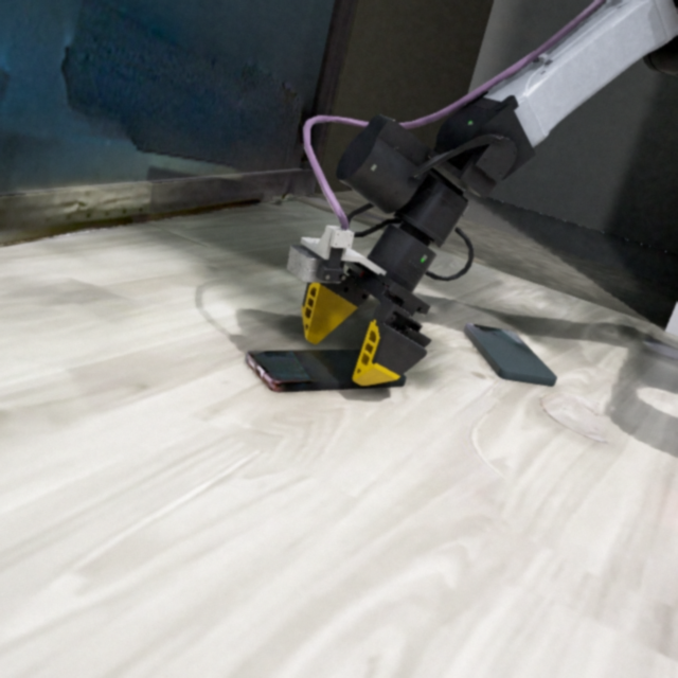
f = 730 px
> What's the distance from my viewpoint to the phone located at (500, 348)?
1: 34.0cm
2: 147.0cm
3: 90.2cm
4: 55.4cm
3
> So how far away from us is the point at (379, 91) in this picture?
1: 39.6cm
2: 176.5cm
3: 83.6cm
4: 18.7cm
2
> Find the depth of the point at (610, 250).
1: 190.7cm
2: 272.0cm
1
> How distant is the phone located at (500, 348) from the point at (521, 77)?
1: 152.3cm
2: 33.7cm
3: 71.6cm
2
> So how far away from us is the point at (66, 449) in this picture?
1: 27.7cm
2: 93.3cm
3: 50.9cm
3
